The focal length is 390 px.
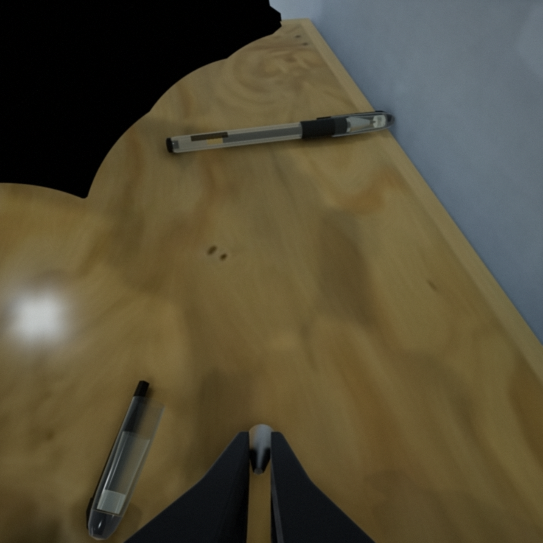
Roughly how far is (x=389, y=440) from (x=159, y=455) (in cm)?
8.6

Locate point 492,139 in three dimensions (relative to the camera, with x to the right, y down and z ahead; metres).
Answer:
(0.103, -0.062, 0.182)

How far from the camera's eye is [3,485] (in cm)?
13.5

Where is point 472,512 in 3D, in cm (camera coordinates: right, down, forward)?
(7.0, 8.3, 13.5)

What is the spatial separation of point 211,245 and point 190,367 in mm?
66

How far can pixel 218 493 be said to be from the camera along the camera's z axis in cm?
7.5

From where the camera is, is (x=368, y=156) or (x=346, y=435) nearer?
(x=346, y=435)

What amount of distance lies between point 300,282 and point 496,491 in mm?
110

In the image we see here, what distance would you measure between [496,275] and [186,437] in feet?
0.539

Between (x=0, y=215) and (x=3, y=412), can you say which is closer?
(x=3, y=412)

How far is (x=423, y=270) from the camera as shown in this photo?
19.6 centimetres

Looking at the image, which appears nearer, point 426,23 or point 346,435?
point 346,435

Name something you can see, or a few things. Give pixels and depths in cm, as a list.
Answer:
- clear pen [186,142]: 23.6 cm

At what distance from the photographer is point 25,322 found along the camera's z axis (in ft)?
0.563

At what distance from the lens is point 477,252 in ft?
0.675

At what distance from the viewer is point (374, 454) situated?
5.71 inches

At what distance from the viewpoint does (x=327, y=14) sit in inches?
12.91

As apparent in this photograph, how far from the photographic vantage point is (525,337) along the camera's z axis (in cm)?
17.6
